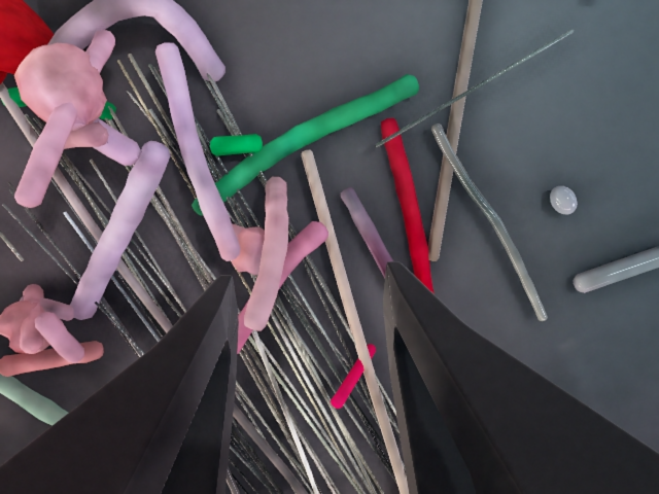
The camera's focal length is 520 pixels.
How far off is the long wooden skewer at pixel (473, 21) from whoever took this picture?
(1) 9 cm (2) 18 cm (3) 34 cm (4) 66 cm

2

camera to the glue stick at pixel (628, 263) distance pls
(1) 7 cm (2) 4 cm (3) 19 cm (4) 12 cm

3

I'd like the distance from the camera to the green bent rod at pixel (409, 84).
(1) 18 cm (2) 10 cm

1

Tell me how far into the scene the short red pipe cleaner at pixel (420, 273) sits, measured from the camera.
(1) 11 cm (2) 6 cm (3) 34 cm (4) 19 cm

4

Relative to the camera, is the surface at (601, 254) farther off than the surface at (473, 442)?
(1) Yes (2) No

1

